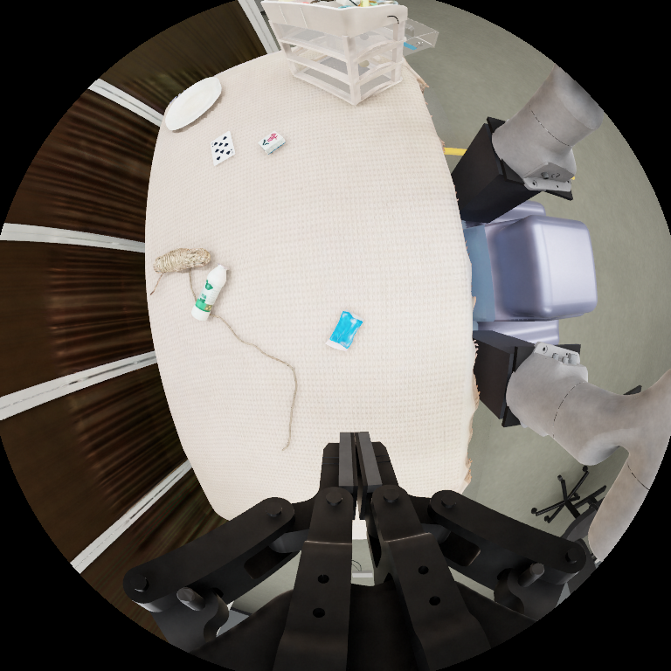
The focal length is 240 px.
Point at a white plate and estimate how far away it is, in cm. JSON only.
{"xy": [178, 114], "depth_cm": 37.5}
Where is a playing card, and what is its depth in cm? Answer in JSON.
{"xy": [224, 141], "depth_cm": 37.9}
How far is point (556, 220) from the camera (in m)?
0.295
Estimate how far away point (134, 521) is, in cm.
42.5
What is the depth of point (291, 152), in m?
0.373
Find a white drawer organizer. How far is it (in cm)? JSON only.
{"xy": [360, 84], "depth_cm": 27.5}
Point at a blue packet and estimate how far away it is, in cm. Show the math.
Position in the image: (351, 324)
Edge pixels: (336, 348), (354, 313)
Span in the image = sqrt((354 - 336)^2 + (348 - 313)^2) = 39 px
True span: about 6.6 cm
Depth = focal length * true span / span in the image = 240 * 6.6 / 39 = 40.6 cm
